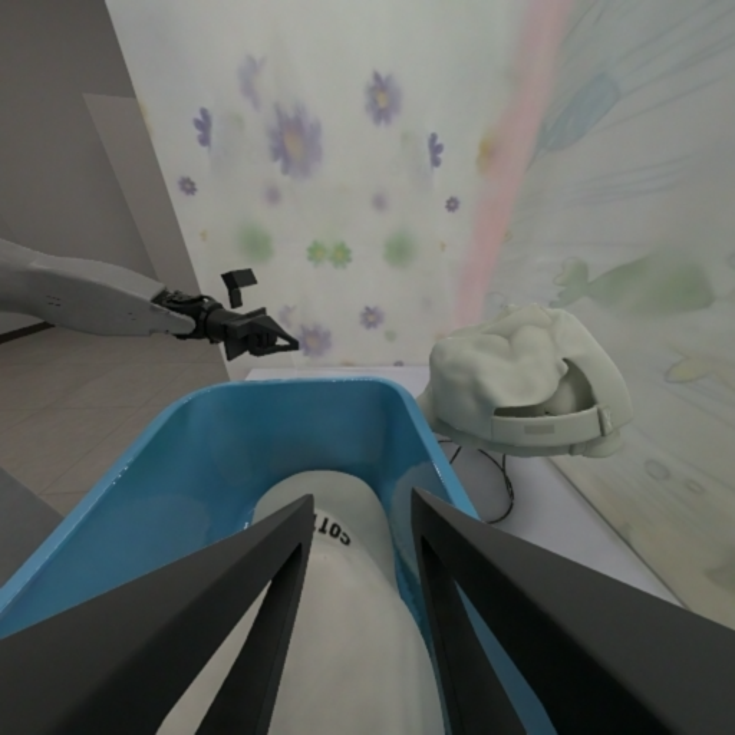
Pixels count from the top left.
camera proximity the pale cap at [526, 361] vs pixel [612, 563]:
the pale cap at [526, 361]
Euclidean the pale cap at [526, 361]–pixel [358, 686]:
203 millimeters
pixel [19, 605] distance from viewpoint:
92 millimeters
